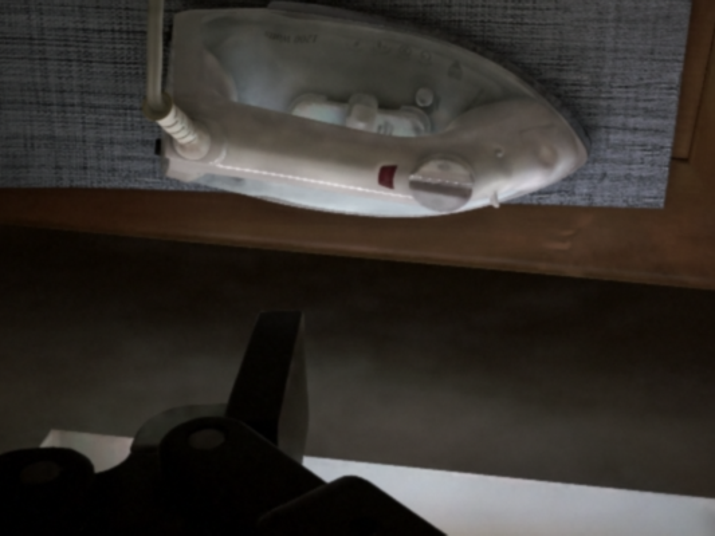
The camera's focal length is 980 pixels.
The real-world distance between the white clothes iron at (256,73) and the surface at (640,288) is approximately 17.6 in.
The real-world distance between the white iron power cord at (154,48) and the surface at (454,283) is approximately 17.4 in.
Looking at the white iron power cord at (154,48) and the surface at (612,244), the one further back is the surface at (612,244).
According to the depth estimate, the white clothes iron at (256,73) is 20.8 in from the camera.
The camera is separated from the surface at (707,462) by 22.8 in.
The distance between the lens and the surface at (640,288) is 33.0 in.
